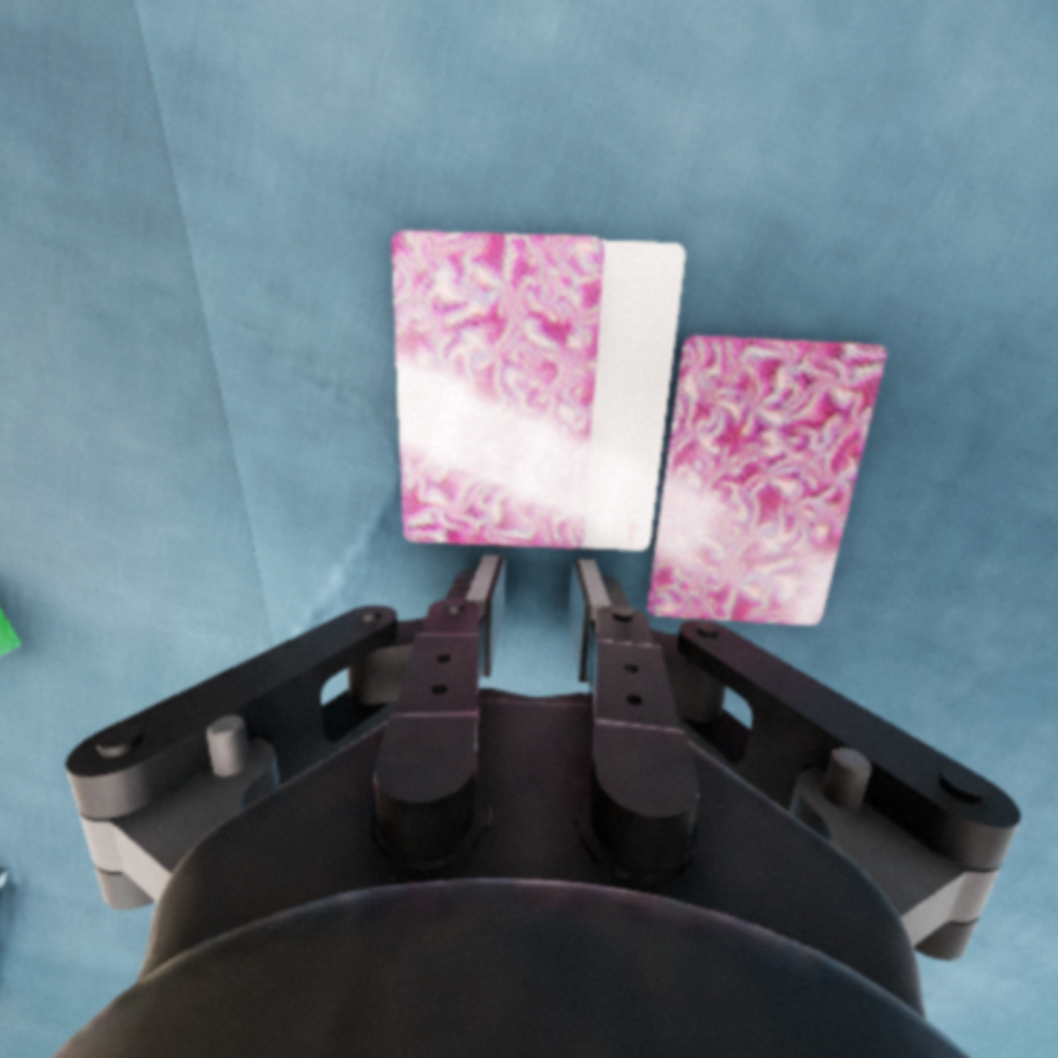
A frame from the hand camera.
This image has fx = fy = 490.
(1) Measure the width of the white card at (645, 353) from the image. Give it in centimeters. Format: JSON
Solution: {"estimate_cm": 2.1}
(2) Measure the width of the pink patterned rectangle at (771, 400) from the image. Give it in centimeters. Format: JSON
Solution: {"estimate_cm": 5.6}
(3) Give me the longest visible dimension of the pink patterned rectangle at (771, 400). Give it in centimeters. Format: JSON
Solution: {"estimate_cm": 8.6}
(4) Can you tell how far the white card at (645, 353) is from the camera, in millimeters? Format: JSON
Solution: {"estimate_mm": 138}
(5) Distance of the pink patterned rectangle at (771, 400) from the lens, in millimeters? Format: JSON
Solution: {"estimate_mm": 141}
